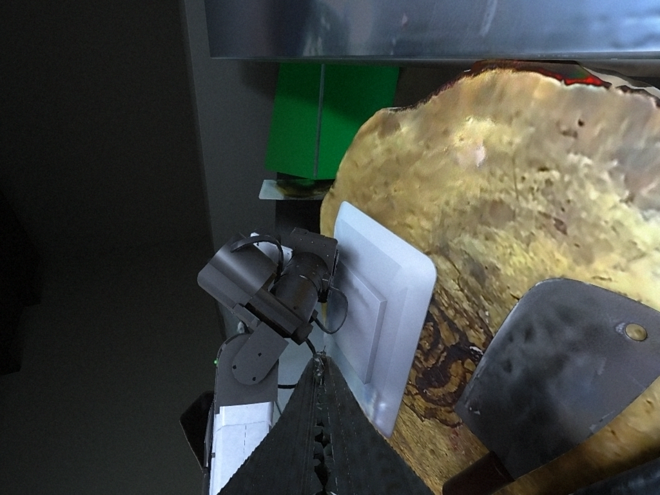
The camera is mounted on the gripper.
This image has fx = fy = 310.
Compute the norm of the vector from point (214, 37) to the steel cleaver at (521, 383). 77.1 inches
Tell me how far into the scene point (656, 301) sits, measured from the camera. 8.3 inches
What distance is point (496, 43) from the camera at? 11.0 inches
